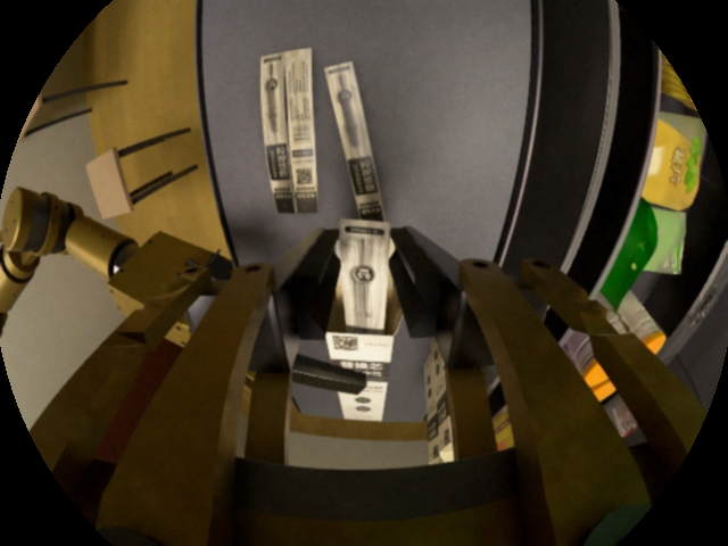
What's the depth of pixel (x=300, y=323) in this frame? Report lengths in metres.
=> It's 0.070 m away.
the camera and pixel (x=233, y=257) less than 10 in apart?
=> Nope.
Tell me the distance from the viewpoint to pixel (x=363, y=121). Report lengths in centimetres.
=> About 21.0 cm.
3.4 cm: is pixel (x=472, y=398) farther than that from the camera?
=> Yep.
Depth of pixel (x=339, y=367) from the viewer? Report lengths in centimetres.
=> 19.2 cm from the camera.
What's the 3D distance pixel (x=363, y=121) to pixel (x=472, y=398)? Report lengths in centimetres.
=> Somewhere around 23.5 cm.
